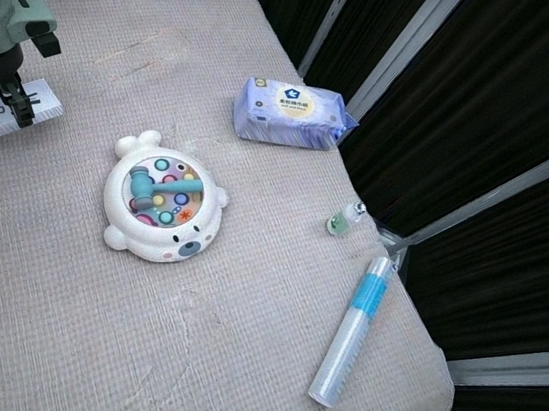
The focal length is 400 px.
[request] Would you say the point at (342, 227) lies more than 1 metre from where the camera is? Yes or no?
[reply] No
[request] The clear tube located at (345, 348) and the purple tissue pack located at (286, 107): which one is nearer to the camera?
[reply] The clear tube
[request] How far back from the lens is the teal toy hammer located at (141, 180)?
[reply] 0.649 metres
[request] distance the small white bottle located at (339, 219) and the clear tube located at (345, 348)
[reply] 0.237 metres
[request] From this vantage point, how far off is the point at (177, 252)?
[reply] 0.675 metres
